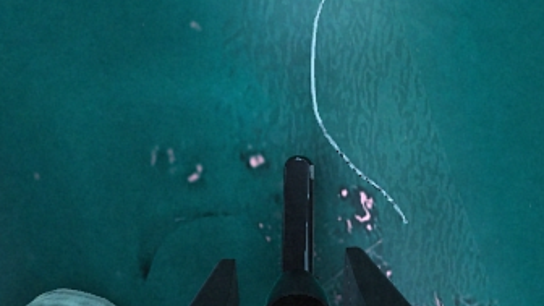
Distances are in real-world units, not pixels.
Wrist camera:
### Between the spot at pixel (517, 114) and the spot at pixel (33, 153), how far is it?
Roughly 10.1 cm

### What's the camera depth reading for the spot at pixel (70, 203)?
Roughly 12.4 cm

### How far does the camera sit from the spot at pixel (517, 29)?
Roughly 11.6 cm

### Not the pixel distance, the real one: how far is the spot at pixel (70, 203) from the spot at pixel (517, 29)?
Roughly 10.0 cm

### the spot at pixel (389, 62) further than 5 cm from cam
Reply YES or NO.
YES

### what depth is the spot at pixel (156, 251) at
Roughly 12.6 cm

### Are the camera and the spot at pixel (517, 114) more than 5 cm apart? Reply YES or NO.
YES

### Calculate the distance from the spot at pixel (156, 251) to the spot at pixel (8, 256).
Roughly 3.2 cm

